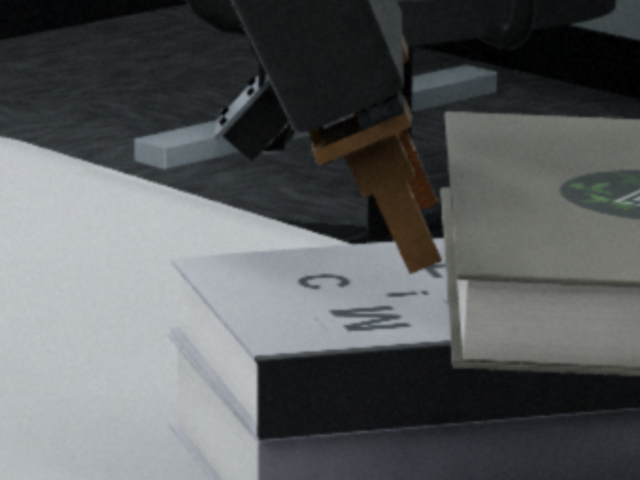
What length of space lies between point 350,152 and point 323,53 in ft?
0.131

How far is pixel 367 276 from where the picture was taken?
1568 millimetres

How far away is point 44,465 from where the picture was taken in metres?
1.697

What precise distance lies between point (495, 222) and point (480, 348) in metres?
0.073

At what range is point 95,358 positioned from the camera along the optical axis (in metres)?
1.855

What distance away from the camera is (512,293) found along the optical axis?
4.284ft

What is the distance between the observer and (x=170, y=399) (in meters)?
1.792

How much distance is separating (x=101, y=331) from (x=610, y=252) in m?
0.608

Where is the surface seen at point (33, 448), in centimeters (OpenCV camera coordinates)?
(-13.7, 10.0, 172.0)

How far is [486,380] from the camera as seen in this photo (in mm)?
1484

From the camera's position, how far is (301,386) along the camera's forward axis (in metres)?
1.462

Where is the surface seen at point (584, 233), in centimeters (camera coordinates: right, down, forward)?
(9.9, -0.2, 135.8)

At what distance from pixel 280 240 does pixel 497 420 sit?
58.8 centimetres

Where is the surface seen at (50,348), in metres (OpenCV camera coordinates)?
(-0.140, 0.056, 1.870)

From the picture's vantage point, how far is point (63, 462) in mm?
1702

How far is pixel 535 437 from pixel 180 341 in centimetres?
17.6

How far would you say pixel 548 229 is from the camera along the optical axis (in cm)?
136.1
